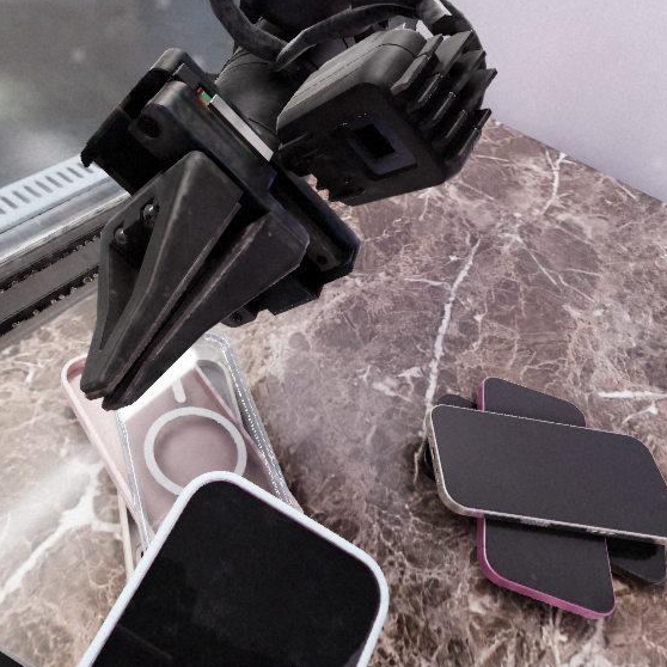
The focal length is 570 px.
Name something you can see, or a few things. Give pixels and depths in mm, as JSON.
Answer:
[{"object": "black phone", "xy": [493, 469], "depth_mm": 351}, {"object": "light blue phone case", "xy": [183, 499], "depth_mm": 173}]

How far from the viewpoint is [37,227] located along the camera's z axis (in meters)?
0.391

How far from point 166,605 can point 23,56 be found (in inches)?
23.18

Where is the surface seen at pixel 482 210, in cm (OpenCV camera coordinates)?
(13.9, -12.0, 60.1)

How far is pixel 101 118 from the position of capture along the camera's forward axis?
50.7 cm

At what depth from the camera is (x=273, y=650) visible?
0.167m

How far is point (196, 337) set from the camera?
176mm

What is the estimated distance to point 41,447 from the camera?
288 millimetres

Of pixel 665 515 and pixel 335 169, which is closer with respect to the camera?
pixel 335 169

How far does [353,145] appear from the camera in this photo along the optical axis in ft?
0.501

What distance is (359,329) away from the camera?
432 mm

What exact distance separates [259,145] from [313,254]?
48mm

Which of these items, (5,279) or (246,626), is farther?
(5,279)

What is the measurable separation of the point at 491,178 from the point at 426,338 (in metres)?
0.282

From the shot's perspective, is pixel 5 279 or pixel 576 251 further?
pixel 576 251

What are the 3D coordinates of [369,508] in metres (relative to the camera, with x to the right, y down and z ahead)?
(0.018, 0.102, 0.335)

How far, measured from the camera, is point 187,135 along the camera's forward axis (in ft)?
0.575

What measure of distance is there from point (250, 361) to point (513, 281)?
0.879 feet
